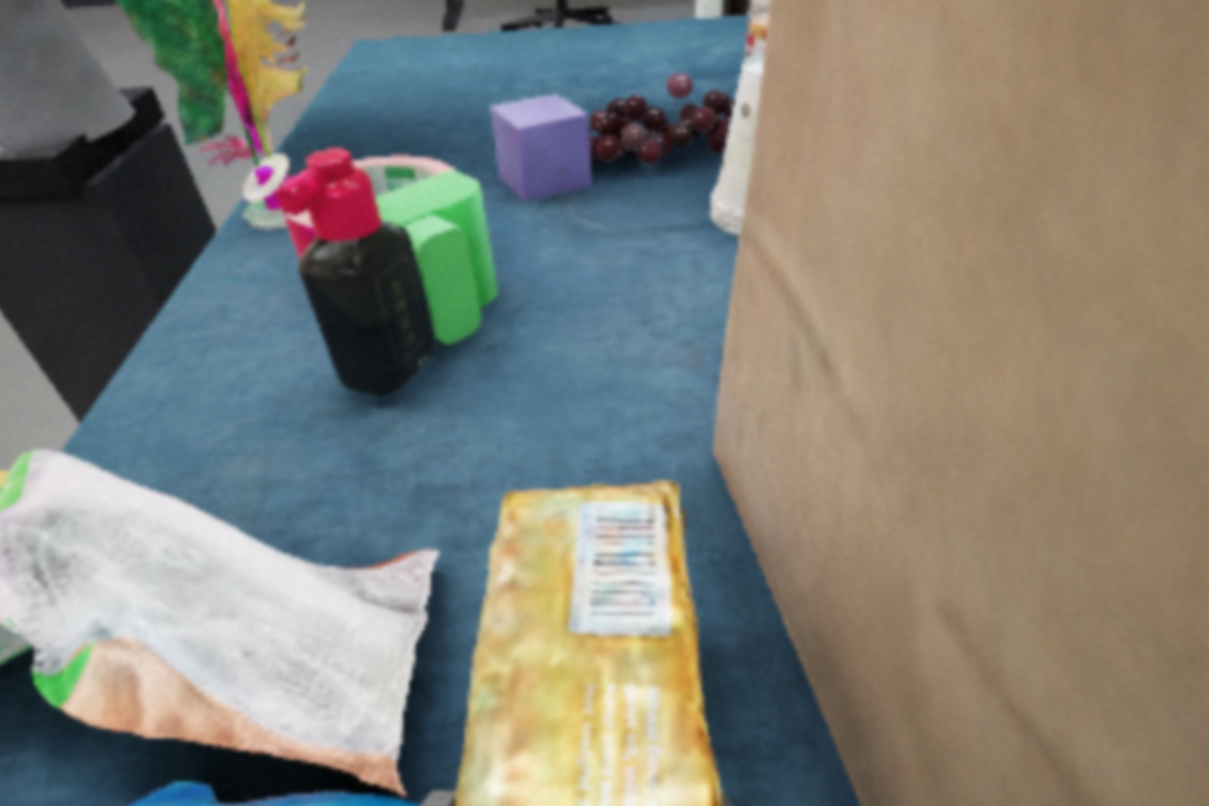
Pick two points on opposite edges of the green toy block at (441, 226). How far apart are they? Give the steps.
Real size ≈ 7.2 cm
Edges: (421, 181), (479, 308)
Size in the image = √((479 − 421)² + (308 − 181)²) = 140 px
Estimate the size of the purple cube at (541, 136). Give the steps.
Real size ≈ 6.6 cm
Edges: (536, 98), (549, 196)
Size in the image = √((549 − 536)² + (196 − 98)²) = 99 px
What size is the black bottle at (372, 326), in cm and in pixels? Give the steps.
Real size ≈ 7.3 cm
Edges: (351, 240), (390, 396)
Size in the image = √((390 − 351)² + (396 − 240)²) = 161 px
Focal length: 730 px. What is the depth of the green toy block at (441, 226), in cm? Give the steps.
Depth = focal length × real size ÷ size in the image = 730 × 7.2 ÷ 140 = 37.5 cm
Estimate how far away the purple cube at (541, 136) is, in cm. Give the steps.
Depth = focal length × real size ÷ size in the image = 730 × 6.6 ÷ 99 = 48.7 cm
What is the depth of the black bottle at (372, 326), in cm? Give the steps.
Depth = focal length × real size ÷ size in the image = 730 × 7.3 ÷ 161 = 33.1 cm
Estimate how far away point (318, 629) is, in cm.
21.0
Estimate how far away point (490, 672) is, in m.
0.143
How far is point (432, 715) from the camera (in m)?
0.226
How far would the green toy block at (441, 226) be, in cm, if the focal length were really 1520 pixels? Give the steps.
Depth = focal length × real size ÷ size in the image = 1520 × 7.2 ÷ 140 = 78.2 cm
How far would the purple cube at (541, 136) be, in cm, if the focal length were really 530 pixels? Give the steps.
Depth = focal length × real size ÷ size in the image = 530 × 6.6 ÷ 99 = 35.3 cm
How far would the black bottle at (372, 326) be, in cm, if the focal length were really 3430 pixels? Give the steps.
Depth = focal length × real size ÷ size in the image = 3430 × 7.3 ÷ 161 = 155.5 cm
